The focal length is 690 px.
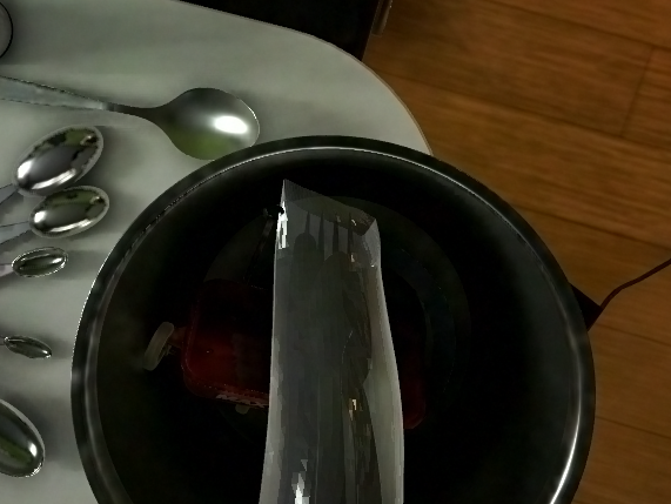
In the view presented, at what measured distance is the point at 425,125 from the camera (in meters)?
1.021

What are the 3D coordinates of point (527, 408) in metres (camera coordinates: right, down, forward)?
(0.076, 0.062, 0.278)

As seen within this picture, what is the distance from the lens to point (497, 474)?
27.8cm

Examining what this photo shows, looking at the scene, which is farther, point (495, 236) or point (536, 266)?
point (495, 236)

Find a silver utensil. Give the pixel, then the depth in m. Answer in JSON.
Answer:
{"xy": [228, 123], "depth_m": 0.314}

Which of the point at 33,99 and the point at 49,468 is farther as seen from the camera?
the point at 49,468

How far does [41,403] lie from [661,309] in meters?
0.944

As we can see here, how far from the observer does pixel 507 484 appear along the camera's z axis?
0.873 feet

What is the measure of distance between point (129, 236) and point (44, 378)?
0.152m

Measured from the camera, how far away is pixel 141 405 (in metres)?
0.281

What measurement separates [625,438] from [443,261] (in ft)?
2.888

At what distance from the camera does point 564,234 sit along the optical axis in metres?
1.034

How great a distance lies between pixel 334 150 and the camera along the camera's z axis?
23.2cm

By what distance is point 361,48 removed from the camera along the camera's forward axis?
1.790ft

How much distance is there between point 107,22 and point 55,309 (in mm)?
139

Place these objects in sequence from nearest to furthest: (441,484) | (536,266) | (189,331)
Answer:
1. (536,266)
2. (189,331)
3. (441,484)

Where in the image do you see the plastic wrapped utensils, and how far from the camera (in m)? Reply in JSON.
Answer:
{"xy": [314, 439], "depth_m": 0.225}

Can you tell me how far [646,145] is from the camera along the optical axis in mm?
1019

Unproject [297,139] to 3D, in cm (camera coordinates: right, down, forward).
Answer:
(-1.2, -3.6, 21.7)
